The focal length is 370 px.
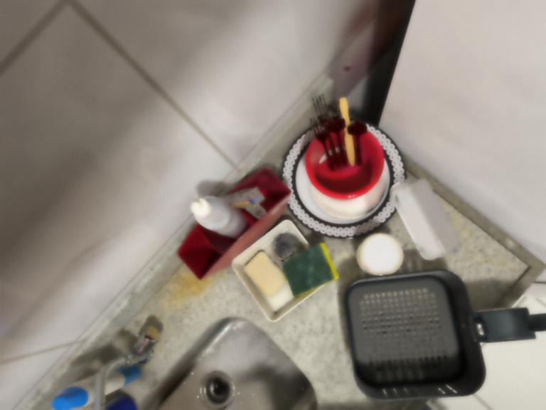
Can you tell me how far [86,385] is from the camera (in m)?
0.658

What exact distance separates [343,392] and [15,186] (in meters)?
0.666

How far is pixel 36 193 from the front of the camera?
0.378 m

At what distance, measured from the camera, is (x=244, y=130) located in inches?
24.99

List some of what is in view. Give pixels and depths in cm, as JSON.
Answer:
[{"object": "white plastic container", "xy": [416, 201], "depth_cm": 67.8}, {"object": "beige soap bar", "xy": [266, 278], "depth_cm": 78.0}, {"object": "black basket", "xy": [496, 325], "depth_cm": 60.5}, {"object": "round white container", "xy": [381, 246], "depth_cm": 68.0}, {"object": "chrome faucet spout", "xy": [99, 403], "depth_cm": 59.8}]

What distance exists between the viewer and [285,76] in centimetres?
61.2

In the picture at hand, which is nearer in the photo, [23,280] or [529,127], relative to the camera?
[23,280]

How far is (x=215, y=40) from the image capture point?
0.424 meters

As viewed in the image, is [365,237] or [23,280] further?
[365,237]

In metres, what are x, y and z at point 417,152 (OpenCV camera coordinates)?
(0.322, -0.116, 0.822)

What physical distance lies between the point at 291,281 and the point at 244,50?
46.0cm

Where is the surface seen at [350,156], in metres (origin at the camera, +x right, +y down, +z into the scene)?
(0.159, -0.099, 0.763)

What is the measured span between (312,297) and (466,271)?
311mm

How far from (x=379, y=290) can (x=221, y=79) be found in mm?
518

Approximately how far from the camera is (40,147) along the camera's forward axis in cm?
34.3

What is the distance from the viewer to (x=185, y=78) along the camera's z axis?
1.409 feet

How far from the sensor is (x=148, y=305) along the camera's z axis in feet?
2.725

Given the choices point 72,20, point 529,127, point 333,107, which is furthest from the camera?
point 333,107
